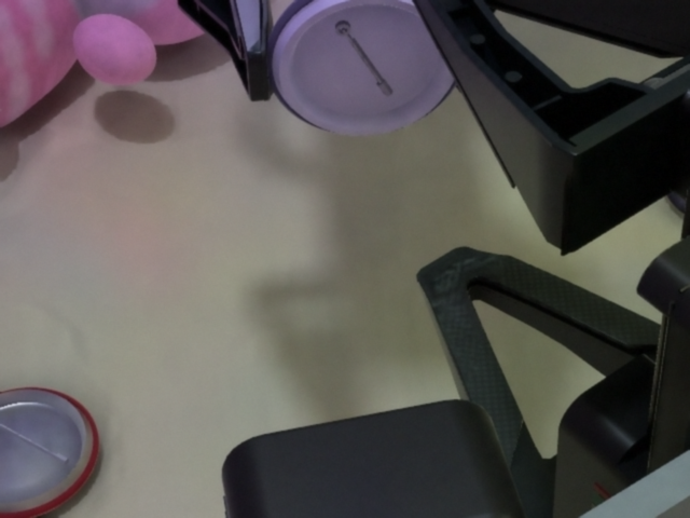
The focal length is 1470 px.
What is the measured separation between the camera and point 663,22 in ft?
0.835

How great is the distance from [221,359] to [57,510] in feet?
0.246

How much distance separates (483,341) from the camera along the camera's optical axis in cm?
31.9

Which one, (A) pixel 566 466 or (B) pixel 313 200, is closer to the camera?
(A) pixel 566 466

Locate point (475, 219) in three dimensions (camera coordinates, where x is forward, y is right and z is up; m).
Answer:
(0.531, 0.047, 0.014)

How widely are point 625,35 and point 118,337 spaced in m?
0.276

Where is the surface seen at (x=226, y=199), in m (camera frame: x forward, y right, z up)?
(0.543, -0.044, 0.022)

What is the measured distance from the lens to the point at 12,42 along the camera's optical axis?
1.794ft

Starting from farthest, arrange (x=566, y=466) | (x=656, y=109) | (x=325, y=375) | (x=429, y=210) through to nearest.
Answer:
1. (x=429, y=210)
2. (x=325, y=375)
3. (x=566, y=466)
4. (x=656, y=109)

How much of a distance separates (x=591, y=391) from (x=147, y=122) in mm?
356

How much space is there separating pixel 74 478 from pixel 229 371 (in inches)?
2.53

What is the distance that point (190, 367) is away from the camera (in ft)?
1.599

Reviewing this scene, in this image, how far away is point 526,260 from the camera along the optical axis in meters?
0.516

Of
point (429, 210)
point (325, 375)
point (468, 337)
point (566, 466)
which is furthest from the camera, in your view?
point (429, 210)

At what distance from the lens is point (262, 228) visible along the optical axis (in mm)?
532

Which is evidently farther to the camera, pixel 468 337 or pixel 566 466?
pixel 468 337

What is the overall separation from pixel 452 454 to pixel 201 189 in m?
0.346

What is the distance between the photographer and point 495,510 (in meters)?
0.206

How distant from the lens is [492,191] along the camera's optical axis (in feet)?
1.775

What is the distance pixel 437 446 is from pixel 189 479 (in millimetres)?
253

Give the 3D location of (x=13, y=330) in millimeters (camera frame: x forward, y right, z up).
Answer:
(501, -113, -24)

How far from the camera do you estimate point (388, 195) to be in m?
0.541

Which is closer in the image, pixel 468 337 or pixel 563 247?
pixel 563 247
